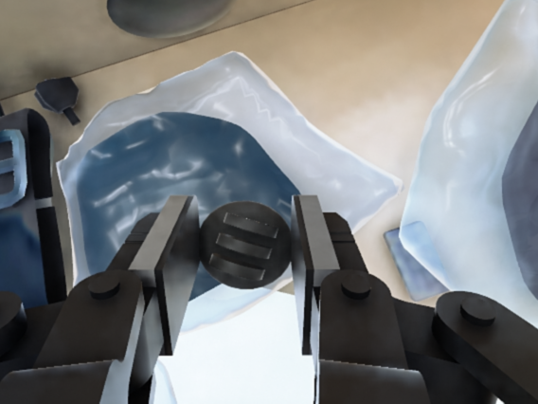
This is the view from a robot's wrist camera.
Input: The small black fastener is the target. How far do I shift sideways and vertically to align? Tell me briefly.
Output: 87mm left and 24mm up in the gripper's own frame.
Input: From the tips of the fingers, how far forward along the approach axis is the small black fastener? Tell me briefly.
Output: The small black fastener: 81mm.
